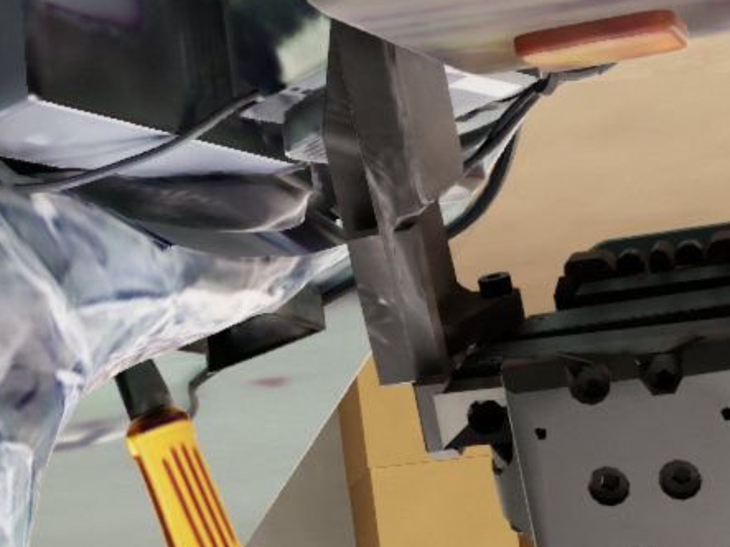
how far away is the thin dark grey cable at x=116, y=165 from the camera in this shot

Around 20.1 inches.

I want to know how far pixel x=206, y=473 is from the camera.

Around 28.3 inches.

distance from pixel x=460, y=369 to the thin dark grey cable at x=116, y=165?

Around 11.2 inches.

Give the depth of pixel x=457, y=308 relative to the camera.

Around 10.4 inches.

